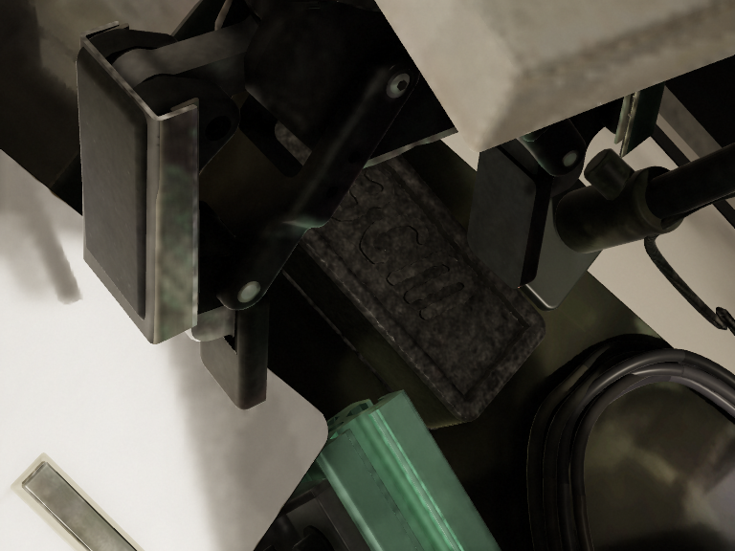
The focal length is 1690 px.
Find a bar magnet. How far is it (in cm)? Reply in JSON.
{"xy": [55, 511], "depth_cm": 46.9}
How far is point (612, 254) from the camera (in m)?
1.57
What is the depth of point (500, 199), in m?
0.43
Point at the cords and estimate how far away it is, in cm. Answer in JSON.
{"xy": [564, 474], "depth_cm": 59.1}
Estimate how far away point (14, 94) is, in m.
1.33
